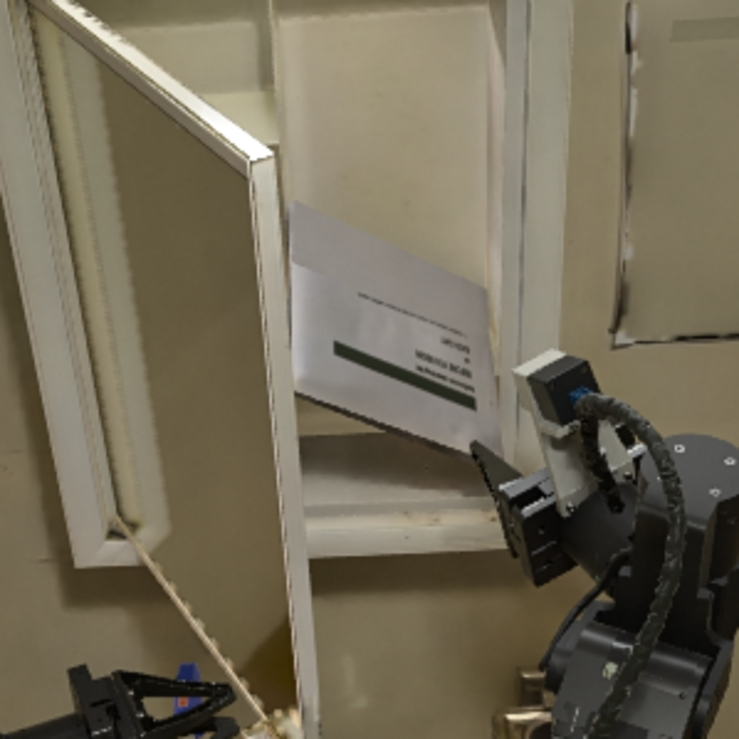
<question>Pick the nearer of pixel column 189, row 530 and the white mirrored cabinet door near column 198, row 312.</question>
<answer>white mirrored cabinet door near column 198, row 312</answer>
<question>Guess how far the printed paper sheet near column 357, row 307 is from the lens. (in m)</question>
<answer>1.083</answer>
<question>Pixel column 275, row 470 vs pixel column 236, row 668: is the first one nearer the camera? Return a boolean.</question>
<answer>True</answer>
<question>How far away does pixel column 58, row 105 sit from the point where this was shot in m?</question>
<answer>0.999</answer>
<question>How far away from the viewer does pixel column 117, row 117 sit in m?</question>
<answer>0.902</answer>
<question>How far off is pixel column 169, row 448 from whoever took this picture in m?</question>
<answer>1.035</answer>
<question>I'd like the distance from the camera to pixel column 562, row 127. (in m)</question>
<answer>1.025</answer>
